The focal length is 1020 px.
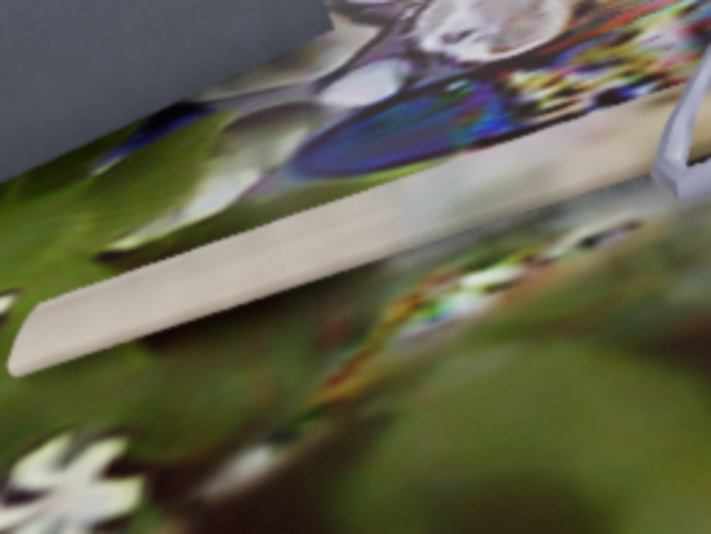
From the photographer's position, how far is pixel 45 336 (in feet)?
0.433

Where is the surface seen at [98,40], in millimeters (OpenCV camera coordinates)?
(-49, -43, 193)

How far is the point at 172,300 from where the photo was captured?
0.127 m

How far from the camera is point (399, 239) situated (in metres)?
0.120

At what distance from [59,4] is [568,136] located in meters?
0.109

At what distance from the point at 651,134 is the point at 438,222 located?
2.5 cm

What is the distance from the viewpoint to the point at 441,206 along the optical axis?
0.121 meters

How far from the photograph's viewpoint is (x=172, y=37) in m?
0.195

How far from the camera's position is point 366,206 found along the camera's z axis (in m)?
0.127

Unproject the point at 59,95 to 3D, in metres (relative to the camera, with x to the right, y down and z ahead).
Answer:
(-0.058, -0.033, 0.196)

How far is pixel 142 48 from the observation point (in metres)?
0.195

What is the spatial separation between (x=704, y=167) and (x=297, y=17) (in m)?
0.111

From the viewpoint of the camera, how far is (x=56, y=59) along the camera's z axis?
0.193 m

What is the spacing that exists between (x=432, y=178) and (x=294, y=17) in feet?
0.271

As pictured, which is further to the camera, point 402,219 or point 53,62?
point 53,62

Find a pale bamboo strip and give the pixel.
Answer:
(596, 148)

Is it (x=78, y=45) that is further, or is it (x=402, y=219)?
(x=78, y=45)
